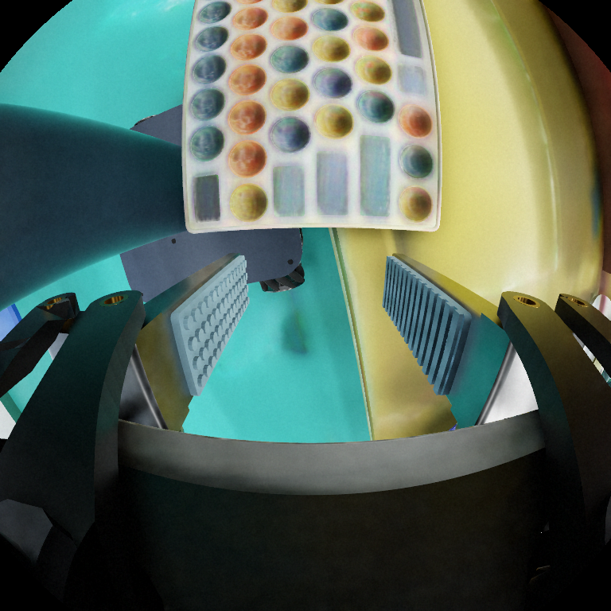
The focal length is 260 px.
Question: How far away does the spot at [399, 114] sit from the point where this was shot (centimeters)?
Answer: roughly 8.8 centimeters

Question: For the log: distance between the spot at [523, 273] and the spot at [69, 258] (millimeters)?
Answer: roughly 317 millimeters

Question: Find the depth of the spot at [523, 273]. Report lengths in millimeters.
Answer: roughly 123 millimeters

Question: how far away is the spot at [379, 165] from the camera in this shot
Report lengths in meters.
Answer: roughly 0.098 meters

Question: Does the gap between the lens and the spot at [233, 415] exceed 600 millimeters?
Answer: yep

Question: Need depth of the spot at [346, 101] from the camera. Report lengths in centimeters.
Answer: roughly 8.7 centimeters

